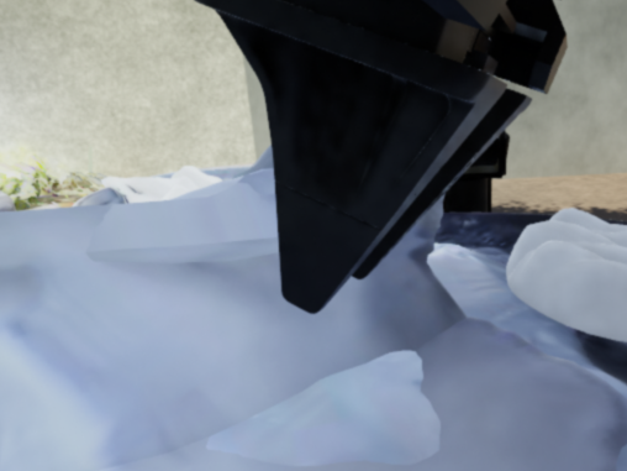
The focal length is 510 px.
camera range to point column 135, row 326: 19.4 centimetres
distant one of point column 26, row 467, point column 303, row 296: point column 26, row 467
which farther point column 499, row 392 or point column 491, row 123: point column 499, row 392
